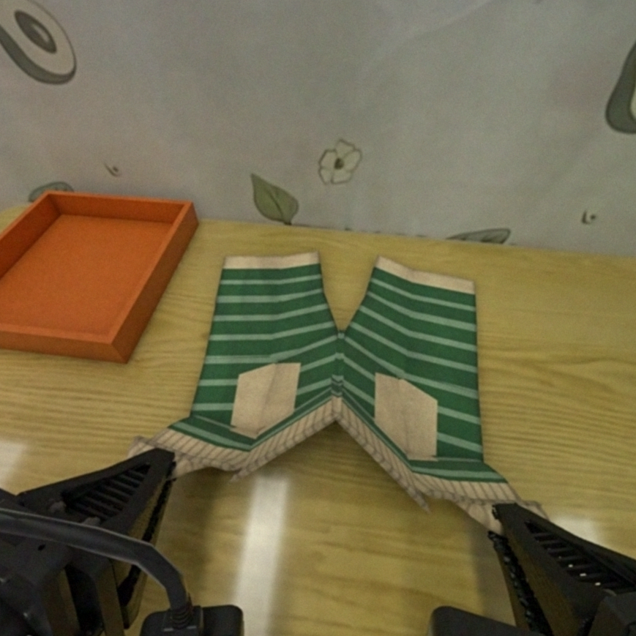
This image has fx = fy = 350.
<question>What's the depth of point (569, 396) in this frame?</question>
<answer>about 351 mm</answer>
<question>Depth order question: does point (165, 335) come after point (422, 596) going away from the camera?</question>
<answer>yes</answer>
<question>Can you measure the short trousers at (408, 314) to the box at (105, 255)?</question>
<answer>about 387 mm</answer>
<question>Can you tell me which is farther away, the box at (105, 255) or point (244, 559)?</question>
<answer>the box at (105, 255)</answer>
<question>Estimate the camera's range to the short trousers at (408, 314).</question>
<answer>about 396 mm</answer>
